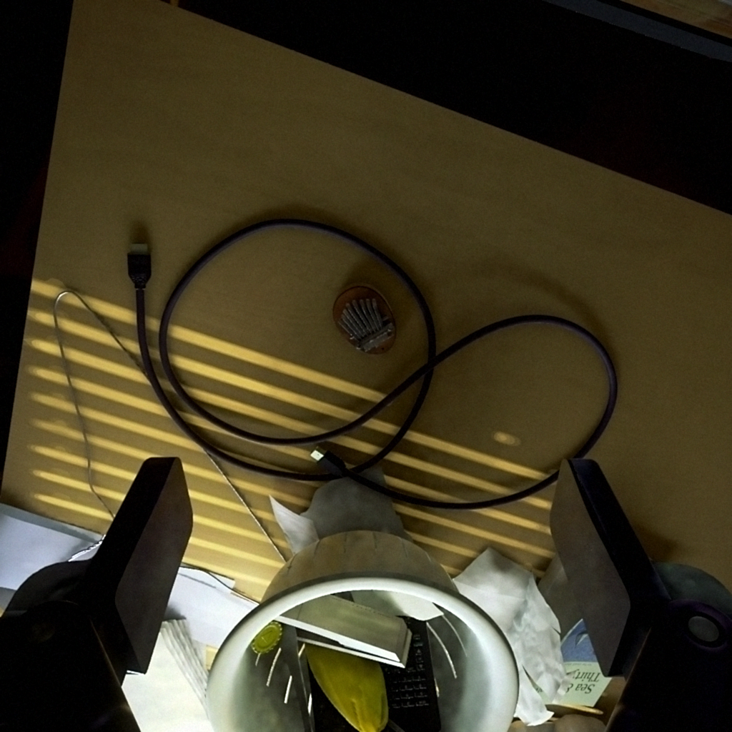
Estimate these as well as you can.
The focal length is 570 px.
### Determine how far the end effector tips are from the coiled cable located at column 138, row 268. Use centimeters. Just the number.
43.4

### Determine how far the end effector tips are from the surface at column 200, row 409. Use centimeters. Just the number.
44.9

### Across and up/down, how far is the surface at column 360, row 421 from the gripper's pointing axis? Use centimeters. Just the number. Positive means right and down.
(-0.6, 23.4)

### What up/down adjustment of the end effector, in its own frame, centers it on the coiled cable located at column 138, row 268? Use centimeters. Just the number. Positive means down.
9.4

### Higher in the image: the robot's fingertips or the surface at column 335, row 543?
the robot's fingertips

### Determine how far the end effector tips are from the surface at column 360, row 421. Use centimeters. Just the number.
40.8

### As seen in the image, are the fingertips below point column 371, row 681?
no

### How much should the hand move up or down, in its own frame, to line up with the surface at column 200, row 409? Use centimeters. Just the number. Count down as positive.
23.1

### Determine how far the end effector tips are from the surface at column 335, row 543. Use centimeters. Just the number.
42.0

